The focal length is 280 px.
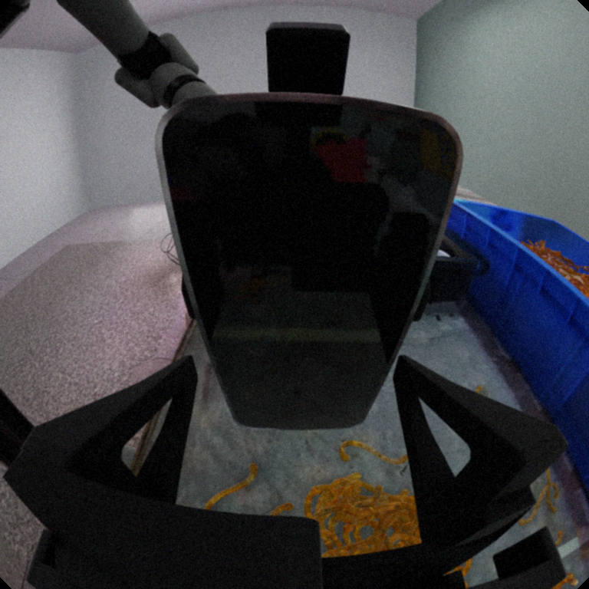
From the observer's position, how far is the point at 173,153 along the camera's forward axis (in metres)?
0.059

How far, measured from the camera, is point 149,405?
2.97 inches

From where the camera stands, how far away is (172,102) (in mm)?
288

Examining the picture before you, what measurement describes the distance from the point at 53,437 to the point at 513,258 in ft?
1.502

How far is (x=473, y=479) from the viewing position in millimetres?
53

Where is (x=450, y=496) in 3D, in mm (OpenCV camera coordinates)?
(48, 62, 61)

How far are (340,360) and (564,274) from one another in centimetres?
56.4

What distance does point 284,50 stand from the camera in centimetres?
10.2

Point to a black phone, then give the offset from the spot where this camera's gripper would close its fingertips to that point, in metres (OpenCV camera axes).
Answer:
(292,186), offset (-0.001, -0.058, -0.052)

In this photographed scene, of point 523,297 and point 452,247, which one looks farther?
point 452,247

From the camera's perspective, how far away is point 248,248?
0.077m

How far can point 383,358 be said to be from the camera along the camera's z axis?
0.108 meters

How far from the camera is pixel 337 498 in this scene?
0.589 ft

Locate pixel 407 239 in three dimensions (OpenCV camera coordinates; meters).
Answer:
(0.032, -0.015, 0.074)

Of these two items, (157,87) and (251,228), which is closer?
(251,228)

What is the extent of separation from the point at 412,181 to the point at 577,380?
344 mm

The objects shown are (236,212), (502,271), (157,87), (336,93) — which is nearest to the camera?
(236,212)

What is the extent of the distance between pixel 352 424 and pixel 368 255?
4.47 inches
